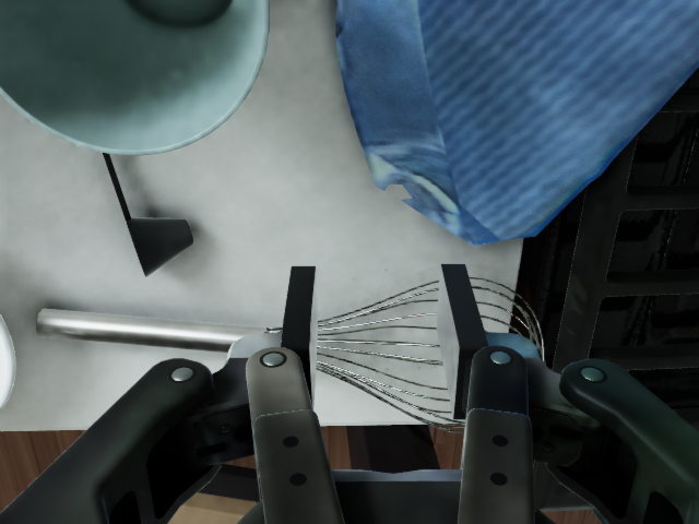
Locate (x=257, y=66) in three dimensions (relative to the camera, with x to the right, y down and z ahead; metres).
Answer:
(-0.028, -0.059, 0.210)

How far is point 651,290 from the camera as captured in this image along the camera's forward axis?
373 millimetres

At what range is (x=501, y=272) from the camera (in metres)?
0.402

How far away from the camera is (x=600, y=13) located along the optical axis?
0.986 feet

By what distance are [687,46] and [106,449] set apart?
0.933 ft

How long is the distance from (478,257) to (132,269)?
19.3 cm

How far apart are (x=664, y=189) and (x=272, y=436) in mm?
293

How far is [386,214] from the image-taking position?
378mm

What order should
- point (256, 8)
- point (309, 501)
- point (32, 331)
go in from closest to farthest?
1. point (309, 501)
2. point (256, 8)
3. point (32, 331)

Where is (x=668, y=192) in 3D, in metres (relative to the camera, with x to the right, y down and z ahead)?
(0.159, -0.034, 0.347)

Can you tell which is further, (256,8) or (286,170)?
(286,170)

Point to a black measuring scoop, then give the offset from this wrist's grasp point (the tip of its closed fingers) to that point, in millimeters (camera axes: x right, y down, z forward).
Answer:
[168, 240], offset (-99, -21, 158)

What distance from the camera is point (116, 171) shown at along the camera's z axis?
35.5 cm

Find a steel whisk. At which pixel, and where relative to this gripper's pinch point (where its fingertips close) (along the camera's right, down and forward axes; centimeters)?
(128, 333), offset (-12.8, 2.8, 18.3)

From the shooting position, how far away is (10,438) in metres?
1.594

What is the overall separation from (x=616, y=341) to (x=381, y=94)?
0.222 metres

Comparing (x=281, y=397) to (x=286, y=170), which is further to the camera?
(x=286, y=170)

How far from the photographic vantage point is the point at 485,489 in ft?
0.369

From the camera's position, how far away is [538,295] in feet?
1.374

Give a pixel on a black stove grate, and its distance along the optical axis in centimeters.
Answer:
(582,301), 37.5 centimeters
